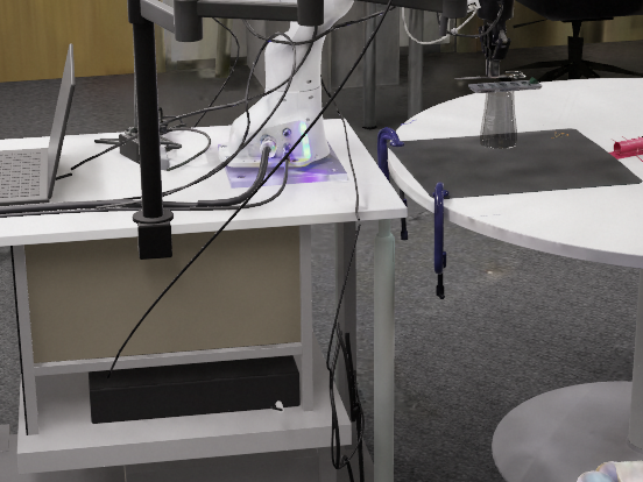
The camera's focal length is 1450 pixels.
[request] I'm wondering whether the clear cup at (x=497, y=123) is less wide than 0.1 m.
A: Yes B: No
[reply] A
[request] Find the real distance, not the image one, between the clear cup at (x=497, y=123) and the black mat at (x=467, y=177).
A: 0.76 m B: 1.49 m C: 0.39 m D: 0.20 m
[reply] D
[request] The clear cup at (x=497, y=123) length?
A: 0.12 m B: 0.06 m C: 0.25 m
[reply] A
